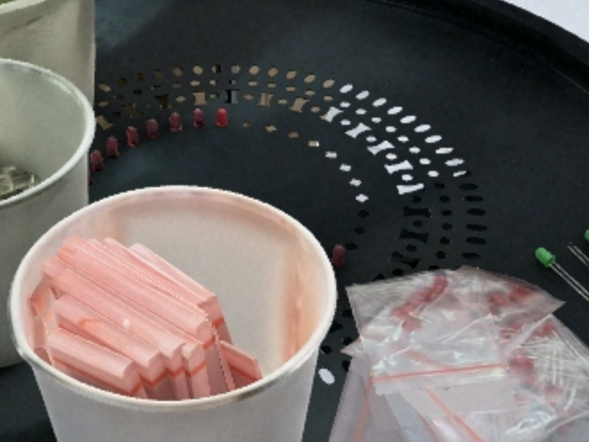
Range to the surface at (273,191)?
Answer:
The depth is 0.563 meters.
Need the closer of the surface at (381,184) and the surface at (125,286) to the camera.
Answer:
That would be the surface at (125,286).
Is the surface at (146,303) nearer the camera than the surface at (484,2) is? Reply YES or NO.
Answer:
YES.
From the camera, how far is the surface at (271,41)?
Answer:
I'd say 0.672 meters.
